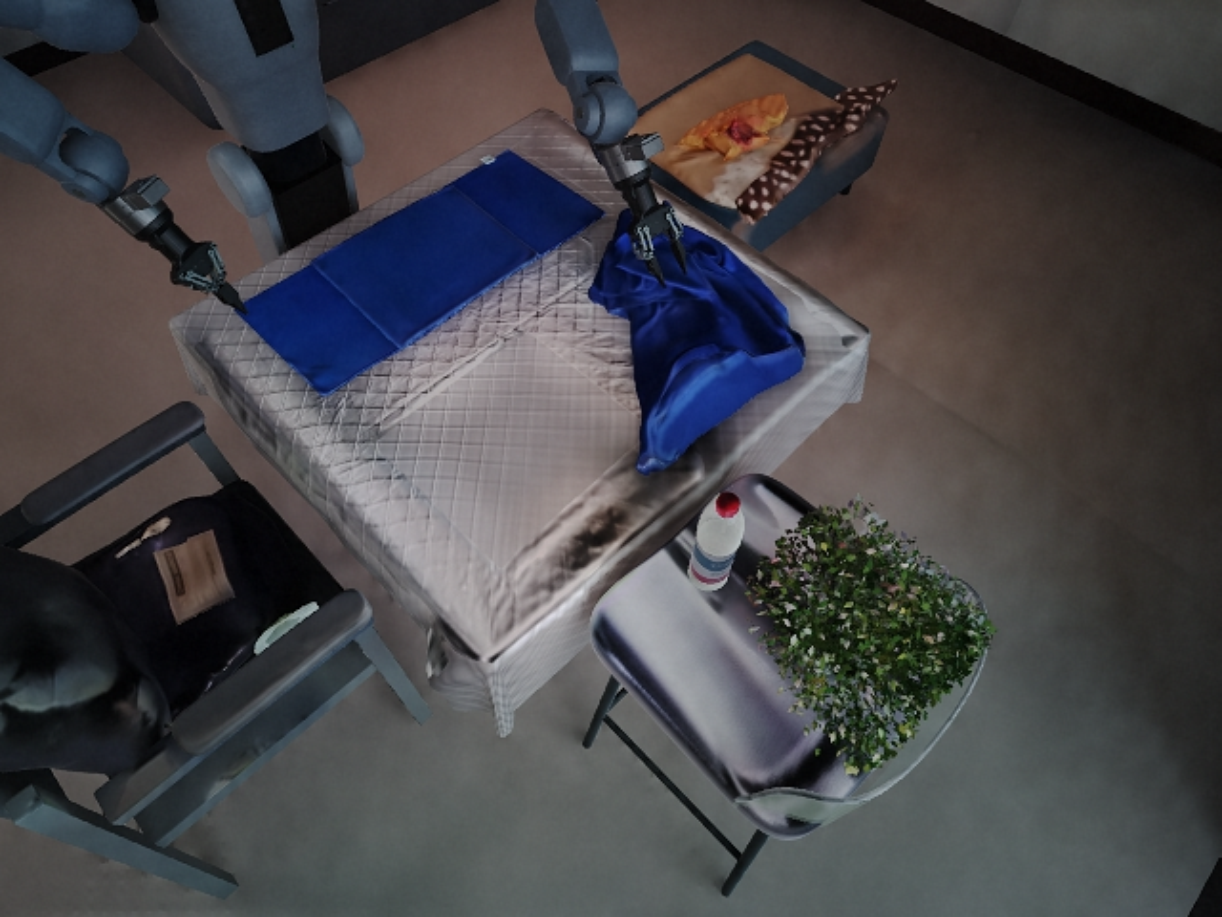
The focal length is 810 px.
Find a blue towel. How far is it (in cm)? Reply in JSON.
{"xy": [310, 316], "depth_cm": 151.4}
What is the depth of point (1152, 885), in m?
1.68
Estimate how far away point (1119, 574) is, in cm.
207.0
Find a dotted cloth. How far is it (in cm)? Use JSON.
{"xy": [858, 104], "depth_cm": 253.2}
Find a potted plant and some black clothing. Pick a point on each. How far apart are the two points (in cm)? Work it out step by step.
Potted plant: pixel (827, 646), depth ≈ 104.7 cm
Black clothing: pixel (207, 658), depth ≈ 132.4 cm
Offset in the image plane ≈ 94.0 cm
Depth offset = 132.4 - 104.7 = 27.7 cm
Straight-line distance = √(offset in the image plane² + depth offset²) = √(94.0² + 27.7²) = 98.0 cm
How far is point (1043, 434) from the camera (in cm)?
230.2
